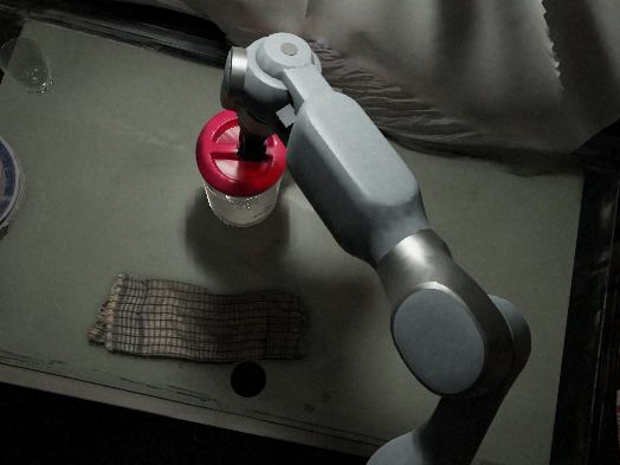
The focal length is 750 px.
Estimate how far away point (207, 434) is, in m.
1.707
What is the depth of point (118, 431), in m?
1.697
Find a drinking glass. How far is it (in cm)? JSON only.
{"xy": [28, 72], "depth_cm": 134.3}
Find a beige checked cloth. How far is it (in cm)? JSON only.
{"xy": [262, 330], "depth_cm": 130.1}
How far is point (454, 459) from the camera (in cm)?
69.1
